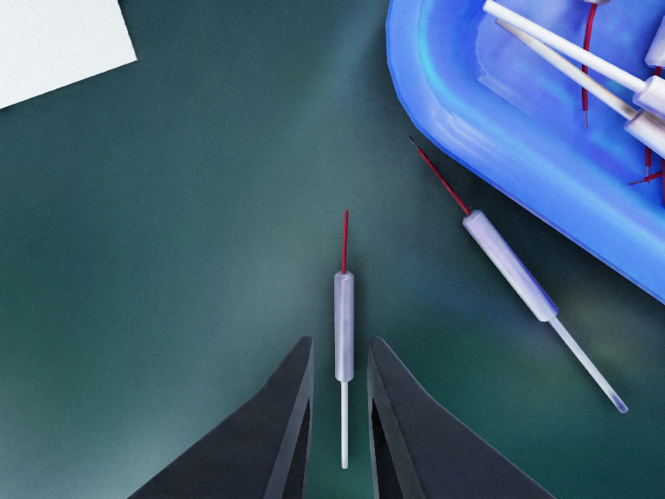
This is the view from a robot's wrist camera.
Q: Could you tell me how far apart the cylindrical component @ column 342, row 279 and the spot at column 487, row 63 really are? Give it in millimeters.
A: 68 mm.
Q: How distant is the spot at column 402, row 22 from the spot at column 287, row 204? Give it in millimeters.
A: 63 mm.
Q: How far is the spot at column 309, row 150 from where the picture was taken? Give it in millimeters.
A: 126 mm.
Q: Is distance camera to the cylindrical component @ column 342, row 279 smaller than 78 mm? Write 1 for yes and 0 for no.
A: 0
